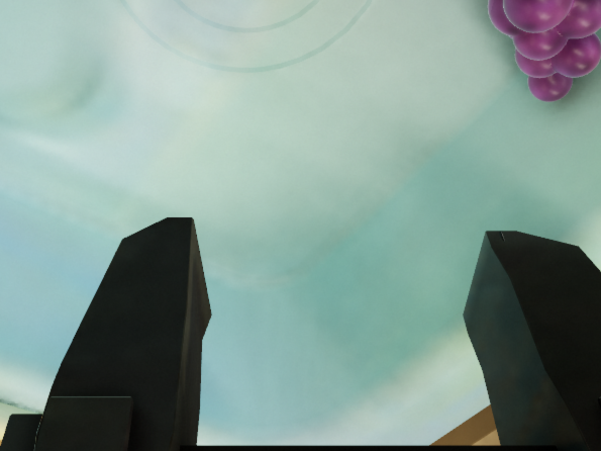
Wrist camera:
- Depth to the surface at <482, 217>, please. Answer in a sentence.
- The surface at <482, 217> sits 18.8 centimeters from the camera.
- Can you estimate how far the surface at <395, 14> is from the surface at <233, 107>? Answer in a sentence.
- The Euclidean distance from the surface at <233, 107> to the surface at <395, 14> measures 4.9 centimeters.
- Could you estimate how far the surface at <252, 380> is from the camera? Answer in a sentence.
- The surface at <252, 380> lies at roughly 22.2 centimeters from the camera.
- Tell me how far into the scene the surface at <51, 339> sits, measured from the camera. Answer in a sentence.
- The camera is separated from the surface at <51, 339> by 19.0 centimeters.
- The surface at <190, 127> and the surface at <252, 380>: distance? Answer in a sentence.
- Between the surface at <190, 127> and the surface at <252, 380>, the distance is 7.7 centimeters.
